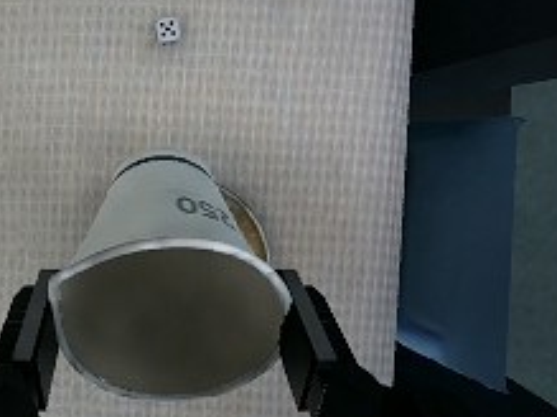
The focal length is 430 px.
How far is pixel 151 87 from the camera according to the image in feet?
0.972

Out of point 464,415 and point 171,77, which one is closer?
point 464,415

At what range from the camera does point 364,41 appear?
341 mm

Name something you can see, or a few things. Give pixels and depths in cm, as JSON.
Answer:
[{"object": "white cup", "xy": [204, 321], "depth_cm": 17.5}]

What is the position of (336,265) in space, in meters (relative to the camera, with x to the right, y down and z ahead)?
(0.037, 0.041, 0.361)

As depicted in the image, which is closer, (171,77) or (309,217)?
(171,77)

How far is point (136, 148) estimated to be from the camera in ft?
0.982

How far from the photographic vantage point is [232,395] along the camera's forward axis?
0.351 metres

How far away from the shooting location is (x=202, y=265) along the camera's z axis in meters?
0.194

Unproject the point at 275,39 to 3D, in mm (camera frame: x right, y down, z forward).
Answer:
(-5, -127, 320)

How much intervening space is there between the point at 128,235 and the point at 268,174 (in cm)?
21.7

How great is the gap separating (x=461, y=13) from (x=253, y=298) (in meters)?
0.476

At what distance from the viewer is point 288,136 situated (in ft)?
1.096

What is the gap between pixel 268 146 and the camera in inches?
13.01

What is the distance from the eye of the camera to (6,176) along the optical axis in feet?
0.891

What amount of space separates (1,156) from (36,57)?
7.9cm

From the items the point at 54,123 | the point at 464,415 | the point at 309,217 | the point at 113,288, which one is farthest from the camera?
the point at 309,217

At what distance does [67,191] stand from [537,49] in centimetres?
43.9
